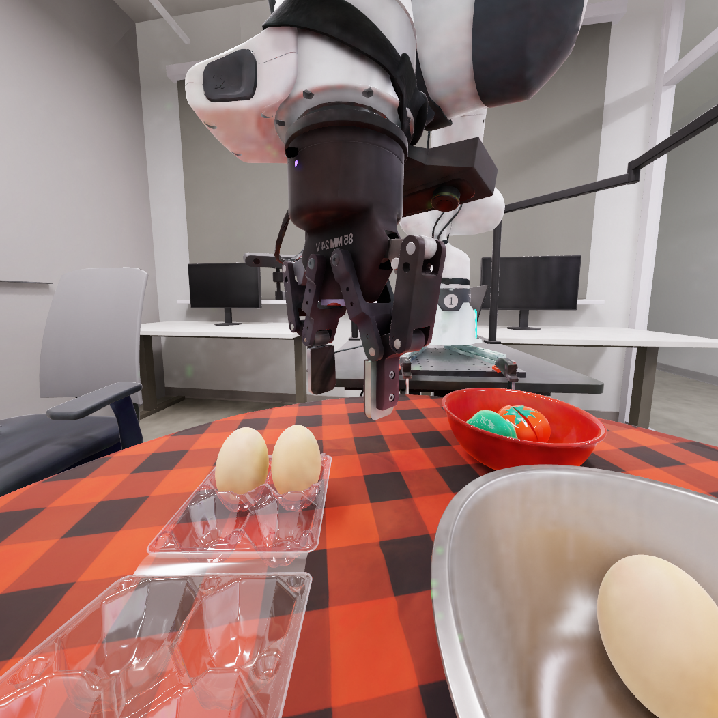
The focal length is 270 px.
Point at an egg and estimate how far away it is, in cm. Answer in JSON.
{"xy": [291, 469], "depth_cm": 22.4}
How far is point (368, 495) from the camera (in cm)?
25.9
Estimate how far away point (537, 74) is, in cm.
18.8
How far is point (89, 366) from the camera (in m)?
1.109
